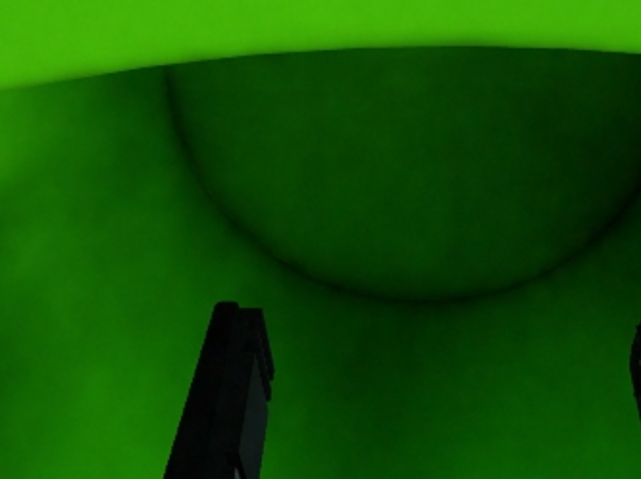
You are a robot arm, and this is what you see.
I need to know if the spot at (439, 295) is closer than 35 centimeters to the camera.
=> no
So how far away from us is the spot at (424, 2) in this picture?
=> 4.9 centimeters
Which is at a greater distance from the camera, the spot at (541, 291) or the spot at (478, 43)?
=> the spot at (541, 291)
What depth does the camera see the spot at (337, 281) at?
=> 45.2 centimeters
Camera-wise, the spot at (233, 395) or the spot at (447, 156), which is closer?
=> the spot at (233, 395)
